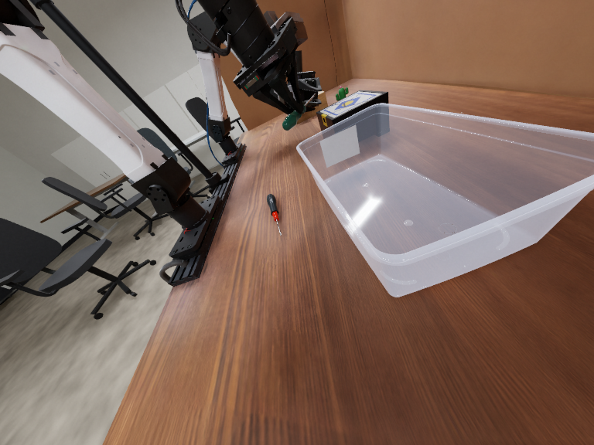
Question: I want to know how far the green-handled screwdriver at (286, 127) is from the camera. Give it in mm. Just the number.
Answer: 295

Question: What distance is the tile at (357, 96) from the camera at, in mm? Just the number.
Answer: 455

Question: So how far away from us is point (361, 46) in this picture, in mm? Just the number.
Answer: 880

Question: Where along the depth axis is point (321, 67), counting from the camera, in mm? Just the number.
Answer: 1056

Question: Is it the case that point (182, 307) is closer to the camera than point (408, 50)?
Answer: Yep.

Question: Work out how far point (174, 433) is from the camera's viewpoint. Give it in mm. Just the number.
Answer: 183

